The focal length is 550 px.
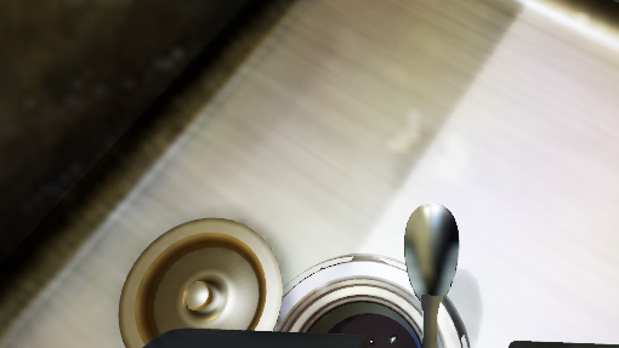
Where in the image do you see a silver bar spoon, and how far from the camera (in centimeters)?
[427, 272], 18.8 centimeters

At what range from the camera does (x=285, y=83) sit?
0.35m

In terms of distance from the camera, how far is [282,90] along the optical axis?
34.8 centimetres

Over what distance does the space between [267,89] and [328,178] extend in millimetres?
72

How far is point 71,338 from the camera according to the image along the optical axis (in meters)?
0.32

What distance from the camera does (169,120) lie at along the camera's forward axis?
34.5cm

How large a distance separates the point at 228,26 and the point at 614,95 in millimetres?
239

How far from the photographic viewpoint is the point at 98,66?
0.29 metres

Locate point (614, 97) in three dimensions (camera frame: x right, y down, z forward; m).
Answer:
(0.183, -0.045, 0.304)

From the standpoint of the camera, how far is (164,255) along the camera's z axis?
0.31 m

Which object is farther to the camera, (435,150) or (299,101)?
(299,101)

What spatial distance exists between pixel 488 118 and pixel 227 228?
0.526ft

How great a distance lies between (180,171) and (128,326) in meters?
0.09

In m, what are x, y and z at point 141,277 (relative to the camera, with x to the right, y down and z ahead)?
(-0.083, 0.051, 0.309)

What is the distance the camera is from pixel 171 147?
1.134ft

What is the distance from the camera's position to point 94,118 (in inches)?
12.07
